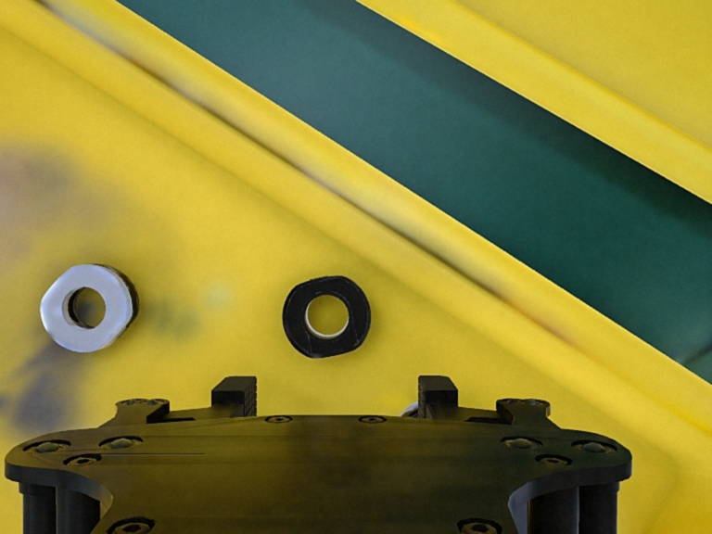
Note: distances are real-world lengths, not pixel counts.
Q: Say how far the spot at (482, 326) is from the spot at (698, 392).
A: About 62 mm.
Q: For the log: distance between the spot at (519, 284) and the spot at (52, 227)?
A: About 148 mm.
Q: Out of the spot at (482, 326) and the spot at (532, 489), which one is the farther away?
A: The spot at (482, 326).
